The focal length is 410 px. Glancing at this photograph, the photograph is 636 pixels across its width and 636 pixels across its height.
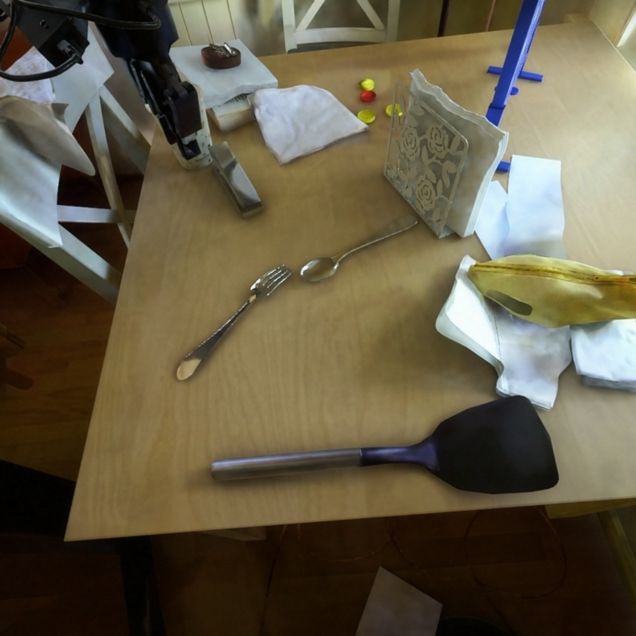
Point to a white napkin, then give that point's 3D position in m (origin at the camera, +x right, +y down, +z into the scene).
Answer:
(280, 120), at (-0.067, -0.354, 0.737)

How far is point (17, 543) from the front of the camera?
2.008 feet

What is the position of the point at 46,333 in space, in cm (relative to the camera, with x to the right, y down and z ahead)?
(-95.3, 5.4, 144.2)

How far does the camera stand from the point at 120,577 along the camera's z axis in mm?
1049

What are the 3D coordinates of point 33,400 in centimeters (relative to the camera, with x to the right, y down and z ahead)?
(-91.0, 26.6, 131.4)

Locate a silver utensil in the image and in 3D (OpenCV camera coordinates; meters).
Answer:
(192,363), at (-0.157, 0.056, 0.511)

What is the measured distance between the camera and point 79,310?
1483mm

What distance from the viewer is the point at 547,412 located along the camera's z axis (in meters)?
0.458

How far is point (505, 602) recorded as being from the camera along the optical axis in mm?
970

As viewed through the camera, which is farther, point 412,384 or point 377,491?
point 412,384

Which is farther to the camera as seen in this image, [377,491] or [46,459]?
[46,459]

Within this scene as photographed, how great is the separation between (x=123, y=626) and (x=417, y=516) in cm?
77.1

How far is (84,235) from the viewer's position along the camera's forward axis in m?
1.673

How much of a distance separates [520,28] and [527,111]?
0.852ft

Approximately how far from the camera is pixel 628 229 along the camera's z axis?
580 millimetres

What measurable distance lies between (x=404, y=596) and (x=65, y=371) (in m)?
1.213

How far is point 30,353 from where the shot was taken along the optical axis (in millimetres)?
1406

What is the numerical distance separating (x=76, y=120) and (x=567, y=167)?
0.789m

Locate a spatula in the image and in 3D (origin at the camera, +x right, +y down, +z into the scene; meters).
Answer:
(503, 446), at (0.186, 0.129, 0.413)

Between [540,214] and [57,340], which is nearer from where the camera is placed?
[540,214]
